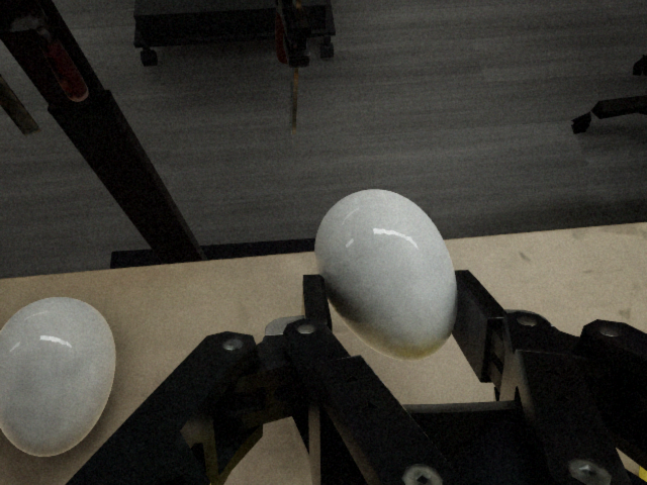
Which is nearer to us in this shot, the egg @ (374, 285) or the point at (244, 214)? Tell me briefly. The egg @ (374, 285) is closest.
Which is nearest the camera out of the point at (172, 186) and the point at (368, 343)? Tell me briefly. The point at (368, 343), by the look of it.
How much further away from here is the point at (198, 103) than the point at (42, 49)? Tell me briefly. By about 1.01 metres.
How far is the point at (633, 203) from me, looking through this camera? Tell me briefly. Maybe 1.35 metres.
